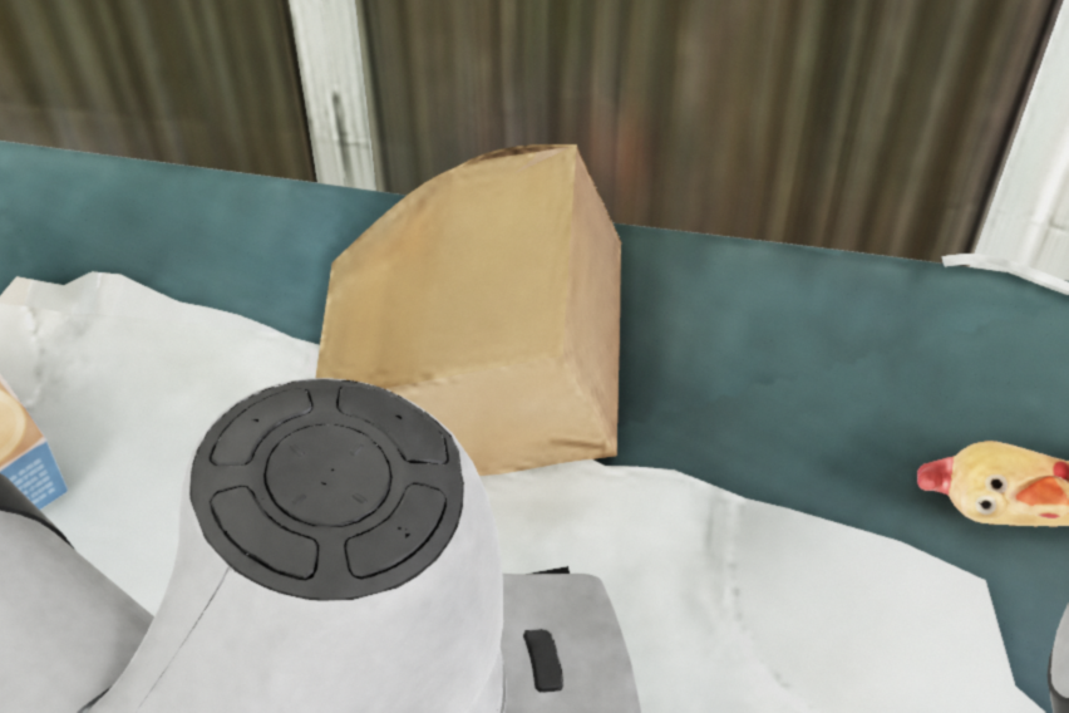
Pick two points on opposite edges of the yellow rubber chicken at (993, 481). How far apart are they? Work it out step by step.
Real size ≈ 3.6 cm
Opposite edges: (991, 523), (996, 442)
Apparent size = √((996 − 991)² + (523 − 442)²) = 81 px
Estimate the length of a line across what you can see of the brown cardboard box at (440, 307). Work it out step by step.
Real size ≈ 14.4 cm
Opposite edges: (326, 306), (619, 311)
Apparent size = √((619 − 326)² + (311 − 306)²) = 293 px
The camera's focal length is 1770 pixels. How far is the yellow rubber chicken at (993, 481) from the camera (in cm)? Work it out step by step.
Depth = focal length × real size ÷ apparent size = 1770 × 3.6 ÷ 81 = 78.7 cm
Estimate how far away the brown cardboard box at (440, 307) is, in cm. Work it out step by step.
Depth = focal length × real size ÷ apparent size = 1770 × 14.4 ÷ 293 = 87.0 cm
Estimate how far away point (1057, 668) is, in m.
0.464
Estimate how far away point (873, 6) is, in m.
1.098
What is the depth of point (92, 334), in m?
0.883
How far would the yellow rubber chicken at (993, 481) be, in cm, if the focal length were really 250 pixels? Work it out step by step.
Depth = focal length × real size ÷ apparent size = 250 × 3.6 ÷ 81 = 11.1 cm
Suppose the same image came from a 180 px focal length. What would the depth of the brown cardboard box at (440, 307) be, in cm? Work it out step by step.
Depth = focal length × real size ÷ apparent size = 180 × 14.4 ÷ 293 = 8.8 cm
